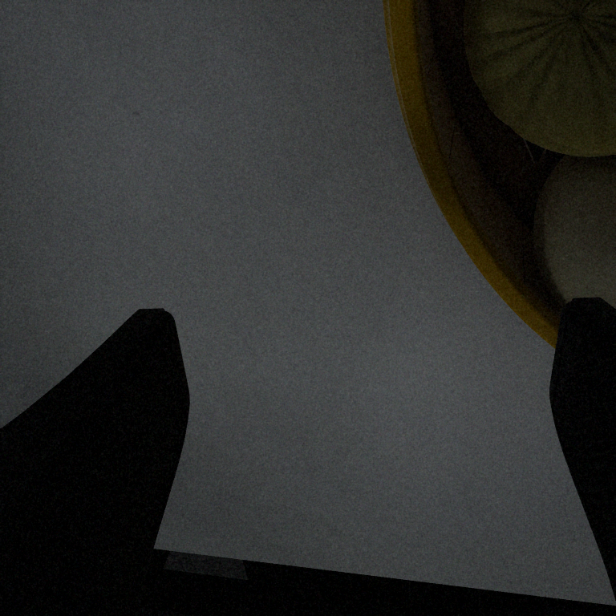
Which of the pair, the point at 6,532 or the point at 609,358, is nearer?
the point at 6,532

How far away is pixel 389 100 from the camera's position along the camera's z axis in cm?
20.6

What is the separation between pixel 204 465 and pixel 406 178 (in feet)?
0.557

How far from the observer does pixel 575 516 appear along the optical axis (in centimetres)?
28.7

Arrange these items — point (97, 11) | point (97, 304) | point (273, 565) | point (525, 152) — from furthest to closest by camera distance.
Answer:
point (273, 565) > point (97, 304) > point (97, 11) > point (525, 152)

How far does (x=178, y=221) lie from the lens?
0.247m

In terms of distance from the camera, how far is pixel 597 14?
12.3 centimetres

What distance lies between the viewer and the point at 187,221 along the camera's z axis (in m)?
0.246

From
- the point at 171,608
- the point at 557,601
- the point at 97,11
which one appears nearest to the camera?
the point at 97,11

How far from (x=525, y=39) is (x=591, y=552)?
0.237m

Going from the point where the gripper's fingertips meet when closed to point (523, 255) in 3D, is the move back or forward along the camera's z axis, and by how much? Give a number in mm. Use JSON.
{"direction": "forward", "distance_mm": 56}

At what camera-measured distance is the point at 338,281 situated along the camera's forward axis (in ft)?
0.810

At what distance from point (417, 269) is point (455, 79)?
77 mm

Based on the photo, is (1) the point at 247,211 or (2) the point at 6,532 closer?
(2) the point at 6,532

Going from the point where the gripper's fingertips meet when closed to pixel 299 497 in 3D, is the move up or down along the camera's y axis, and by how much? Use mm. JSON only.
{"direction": "down", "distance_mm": 78}

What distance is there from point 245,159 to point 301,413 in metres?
0.110

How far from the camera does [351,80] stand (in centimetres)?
20.5

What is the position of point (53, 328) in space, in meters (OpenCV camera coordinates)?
(-0.104, 0.008, 0.292)

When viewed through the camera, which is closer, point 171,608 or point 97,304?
point 97,304

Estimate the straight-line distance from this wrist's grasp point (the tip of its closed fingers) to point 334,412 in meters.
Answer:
0.166

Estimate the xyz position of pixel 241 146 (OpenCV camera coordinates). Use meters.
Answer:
(-0.021, -0.051, 0.225)

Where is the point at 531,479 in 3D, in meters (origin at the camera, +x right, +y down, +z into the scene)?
(0.088, 0.068, 0.281)

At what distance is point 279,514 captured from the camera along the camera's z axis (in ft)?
1.083

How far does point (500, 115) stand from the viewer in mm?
149

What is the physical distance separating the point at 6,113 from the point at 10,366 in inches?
4.76

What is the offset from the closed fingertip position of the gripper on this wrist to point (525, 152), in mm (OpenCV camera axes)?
(45, -46, 57)
